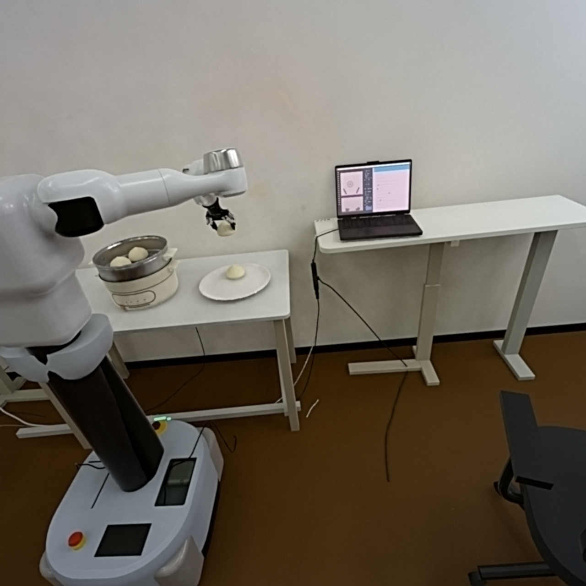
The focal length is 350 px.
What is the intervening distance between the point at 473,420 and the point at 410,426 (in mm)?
303

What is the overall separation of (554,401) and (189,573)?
1.794m

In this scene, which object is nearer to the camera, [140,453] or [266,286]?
[140,453]

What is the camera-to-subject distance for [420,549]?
4.197 feet

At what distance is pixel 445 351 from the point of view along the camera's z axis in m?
2.115

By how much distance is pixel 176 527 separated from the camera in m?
1.104

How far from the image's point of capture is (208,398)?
199.7cm

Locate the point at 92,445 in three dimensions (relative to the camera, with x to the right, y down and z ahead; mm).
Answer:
(-626, 476, 1087)

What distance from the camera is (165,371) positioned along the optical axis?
2.220 metres

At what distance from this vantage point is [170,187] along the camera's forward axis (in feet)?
2.571

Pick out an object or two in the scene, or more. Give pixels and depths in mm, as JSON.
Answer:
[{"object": "silver steamer", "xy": [151, 242], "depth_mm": 1599}, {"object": "cream cooking vessel", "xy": [156, 279], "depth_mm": 1431}, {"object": "white plate", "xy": [249, 286], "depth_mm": 1524}, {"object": "laptop", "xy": [384, 185], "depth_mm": 1610}, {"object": "cream electric pot", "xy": [145, 300], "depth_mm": 1441}]

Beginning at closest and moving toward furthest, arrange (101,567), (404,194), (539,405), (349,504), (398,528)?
(101,567), (398,528), (349,504), (404,194), (539,405)

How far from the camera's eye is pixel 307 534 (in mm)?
1357

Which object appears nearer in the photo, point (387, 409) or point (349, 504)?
point (349, 504)

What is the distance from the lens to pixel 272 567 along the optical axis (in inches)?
50.32

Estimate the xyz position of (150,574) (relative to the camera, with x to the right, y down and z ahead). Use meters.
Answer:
(-0.425, 0.839, 1.037)

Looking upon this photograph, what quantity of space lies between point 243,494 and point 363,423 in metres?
0.654

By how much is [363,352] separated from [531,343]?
1.002 metres
